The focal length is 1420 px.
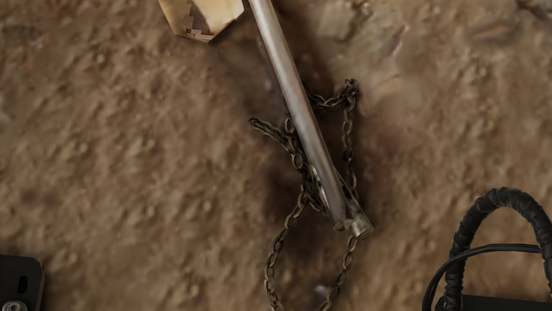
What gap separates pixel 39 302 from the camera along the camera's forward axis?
0.80 meters

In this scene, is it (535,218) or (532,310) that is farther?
(532,310)

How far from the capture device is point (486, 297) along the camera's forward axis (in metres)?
0.79

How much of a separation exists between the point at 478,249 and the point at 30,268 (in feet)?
0.86

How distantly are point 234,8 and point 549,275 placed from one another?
0.34m

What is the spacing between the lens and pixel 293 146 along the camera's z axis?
84.4 cm

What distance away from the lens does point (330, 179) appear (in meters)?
0.82

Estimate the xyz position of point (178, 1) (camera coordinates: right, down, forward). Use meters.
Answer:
(-0.062, -0.098, 0.904)

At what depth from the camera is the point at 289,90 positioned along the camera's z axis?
849mm

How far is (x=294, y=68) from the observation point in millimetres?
858

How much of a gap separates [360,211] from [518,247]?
0.455 feet

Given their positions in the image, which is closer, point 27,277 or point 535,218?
point 535,218

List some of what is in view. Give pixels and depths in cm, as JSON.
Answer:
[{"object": "metal rod", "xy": [291, 83], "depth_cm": 85.0}, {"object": "dark metal chain", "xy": [282, 137], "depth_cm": 84.8}]

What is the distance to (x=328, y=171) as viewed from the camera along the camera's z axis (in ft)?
2.69

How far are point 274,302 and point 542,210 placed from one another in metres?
0.19

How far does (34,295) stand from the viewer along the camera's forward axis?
0.80 m

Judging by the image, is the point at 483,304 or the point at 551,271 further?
the point at 483,304

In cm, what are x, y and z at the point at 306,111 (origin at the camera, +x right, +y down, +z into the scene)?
(1.8, -2.6, 84.0)
